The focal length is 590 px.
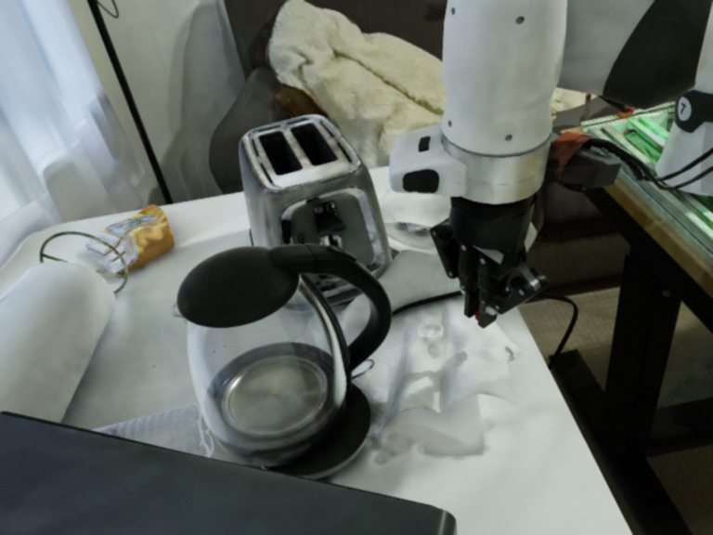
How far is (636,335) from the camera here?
1046 mm

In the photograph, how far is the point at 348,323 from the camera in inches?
29.49

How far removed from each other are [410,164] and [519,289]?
0.153 m

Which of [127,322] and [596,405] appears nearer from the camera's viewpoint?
[127,322]

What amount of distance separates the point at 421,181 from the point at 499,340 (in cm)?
26.9

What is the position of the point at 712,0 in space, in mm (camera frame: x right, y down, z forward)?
(246, -185, 407)

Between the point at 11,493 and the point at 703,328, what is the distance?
5.782ft

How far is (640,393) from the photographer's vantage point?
1.098 metres

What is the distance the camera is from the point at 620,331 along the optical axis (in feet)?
3.623

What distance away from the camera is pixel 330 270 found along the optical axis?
0.562 metres

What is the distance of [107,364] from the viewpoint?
0.781 metres

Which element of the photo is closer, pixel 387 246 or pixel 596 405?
pixel 387 246

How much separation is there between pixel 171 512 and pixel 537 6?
393 millimetres

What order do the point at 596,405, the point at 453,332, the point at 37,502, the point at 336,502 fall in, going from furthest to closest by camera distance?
the point at 596,405 → the point at 453,332 → the point at 37,502 → the point at 336,502

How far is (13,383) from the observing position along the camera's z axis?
64.3 centimetres

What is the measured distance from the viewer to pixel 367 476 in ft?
1.960

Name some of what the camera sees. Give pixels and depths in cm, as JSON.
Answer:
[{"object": "black power cord", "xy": [554, 298], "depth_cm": 79.4}, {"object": "floor lamp", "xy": [94, 5], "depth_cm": 131.7}, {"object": "glass electric kettle", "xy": [295, 362], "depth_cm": 53.7}]

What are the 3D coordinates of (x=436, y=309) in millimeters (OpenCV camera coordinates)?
(105, 55, 768)
